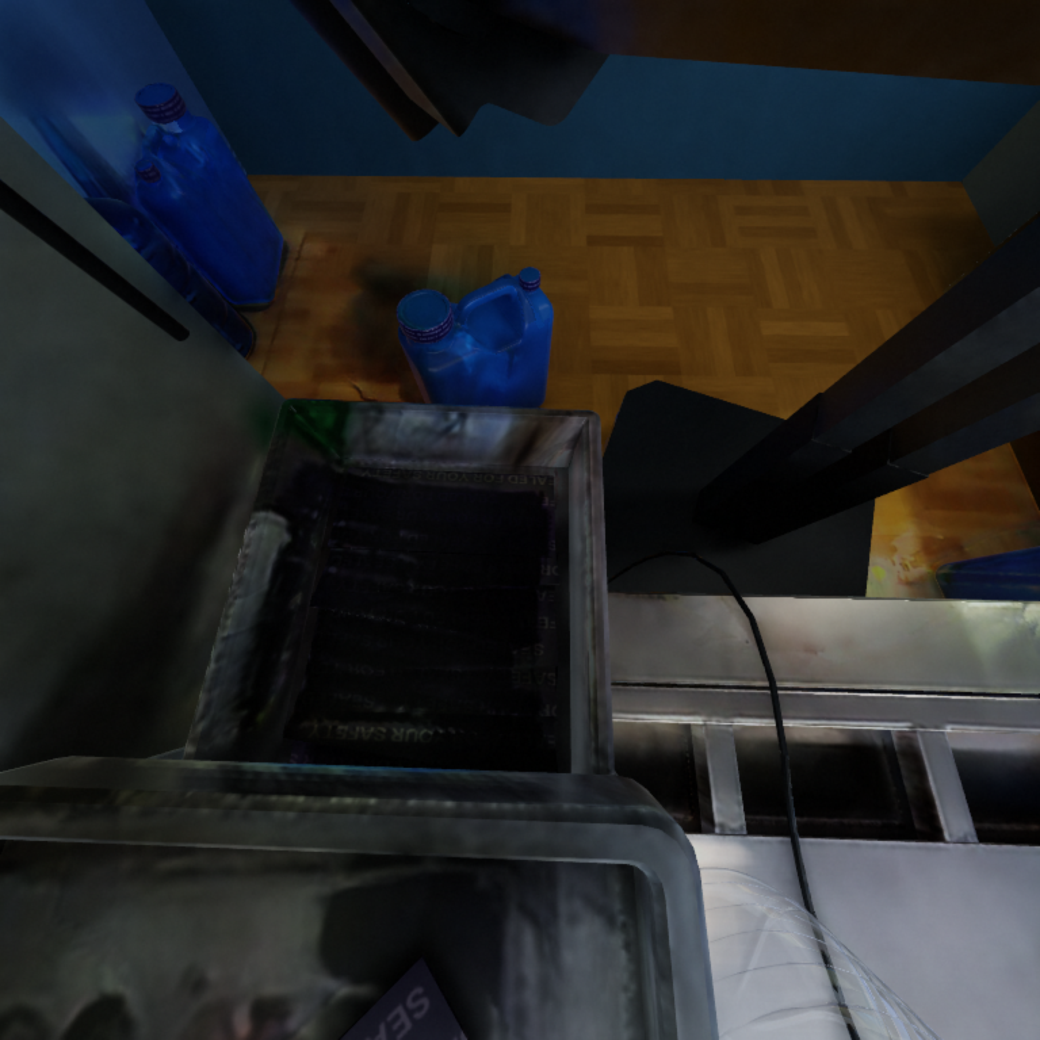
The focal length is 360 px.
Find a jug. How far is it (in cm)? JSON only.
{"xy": [503, 351], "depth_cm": 85.6}
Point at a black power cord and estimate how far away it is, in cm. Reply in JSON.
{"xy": [790, 800], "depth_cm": 26.6}
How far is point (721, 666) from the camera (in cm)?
31.5
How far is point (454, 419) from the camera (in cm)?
13.7
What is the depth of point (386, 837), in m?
0.07
